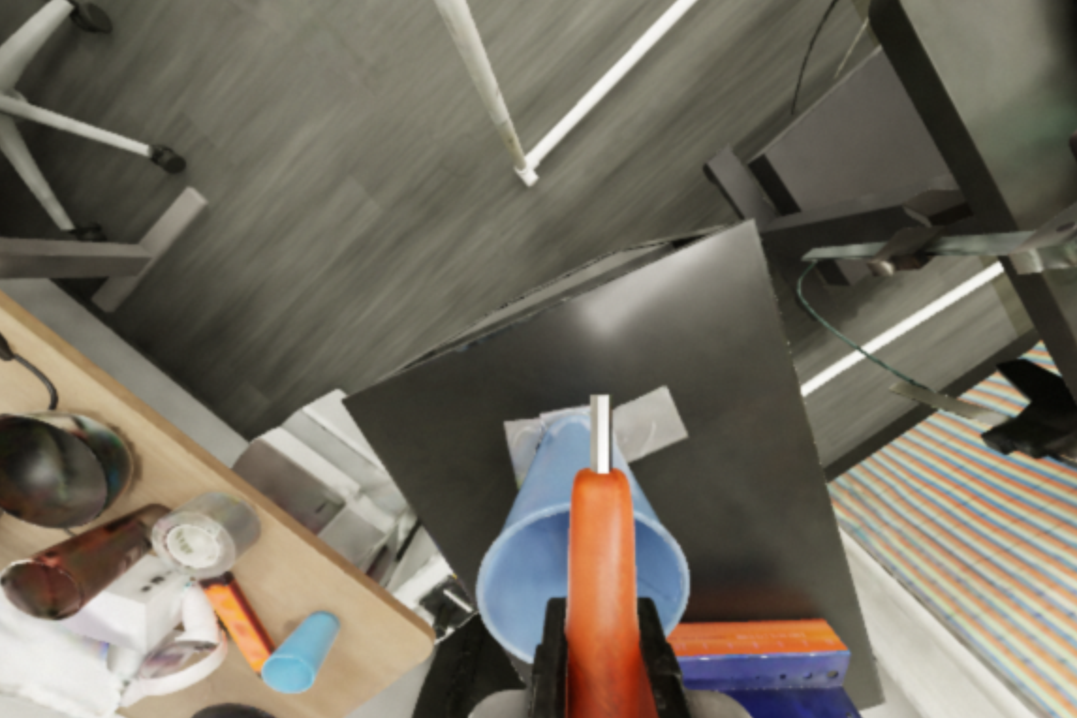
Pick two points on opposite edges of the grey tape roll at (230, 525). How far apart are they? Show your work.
Real size ≈ 11.5 cm
Edge pixels: (186, 501), (228, 569)
Apparent size = √((228 - 186)² + (569 - 501)²) = 80 px
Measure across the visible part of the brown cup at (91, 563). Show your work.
Real size ≈ 7.9 cm
Edge pixels: (78, 534), (103, 590)
Apparent size = √((103 - 78)² + (590 - 534)²) = 61 px
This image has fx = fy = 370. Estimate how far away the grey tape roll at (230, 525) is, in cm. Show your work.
Depth = focal length · real size / apparent size = 370 · 11.5 / 80 = 53.2 cm
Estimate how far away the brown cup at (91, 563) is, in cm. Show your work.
Depth = focal length · real size / apparent size = 370 · 7.9 / 61 = 47.9 cm
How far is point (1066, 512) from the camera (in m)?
0.849
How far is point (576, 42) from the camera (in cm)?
102.3
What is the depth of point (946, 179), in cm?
51.9
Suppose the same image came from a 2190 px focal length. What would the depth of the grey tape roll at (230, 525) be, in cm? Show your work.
Depth = focal length · real size / apparent size = 2190 · 11.5 / 80 = 314.8 cm
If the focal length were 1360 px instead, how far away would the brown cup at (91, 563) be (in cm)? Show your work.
Depth = focal length · real size / apparent size = 1360 · 7.9 / 61 = 176.1 cm
